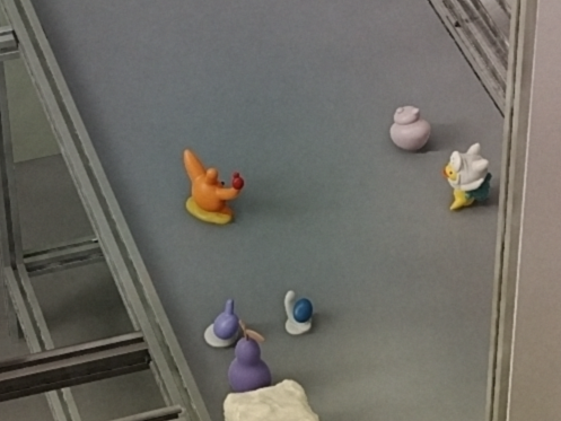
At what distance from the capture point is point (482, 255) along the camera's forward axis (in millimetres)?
2627

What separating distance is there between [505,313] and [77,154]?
2.280 feet

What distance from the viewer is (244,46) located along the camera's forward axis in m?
2.926

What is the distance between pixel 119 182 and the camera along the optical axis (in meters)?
2.730

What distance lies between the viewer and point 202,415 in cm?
242.0

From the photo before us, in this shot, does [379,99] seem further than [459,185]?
Yes

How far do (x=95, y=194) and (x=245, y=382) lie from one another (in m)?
0.352

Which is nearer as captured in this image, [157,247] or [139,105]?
[157,247]

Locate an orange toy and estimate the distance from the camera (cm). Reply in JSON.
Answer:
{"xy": [201, 203], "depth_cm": 266.9}

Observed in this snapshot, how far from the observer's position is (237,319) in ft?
8.235

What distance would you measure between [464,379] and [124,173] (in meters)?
0.493

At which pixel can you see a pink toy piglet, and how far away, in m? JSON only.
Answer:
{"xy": [417, 129], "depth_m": 2.742}

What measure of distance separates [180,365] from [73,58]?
1.866 ft

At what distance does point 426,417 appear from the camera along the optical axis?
2.438m

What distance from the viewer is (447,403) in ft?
8.045

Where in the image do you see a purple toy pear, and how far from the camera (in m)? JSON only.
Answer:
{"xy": [250, 371], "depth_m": 2.433}

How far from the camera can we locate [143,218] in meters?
2.681

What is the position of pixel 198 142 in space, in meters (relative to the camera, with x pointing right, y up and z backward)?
(-0.093, 0.076, -2.784)

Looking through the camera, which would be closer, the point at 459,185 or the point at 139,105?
the point at 459,185

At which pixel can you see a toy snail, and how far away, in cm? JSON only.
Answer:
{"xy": [294, 325], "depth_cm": 253.6}

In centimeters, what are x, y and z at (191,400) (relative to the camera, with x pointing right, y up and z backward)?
(-8.8, -18.8, -244.8)
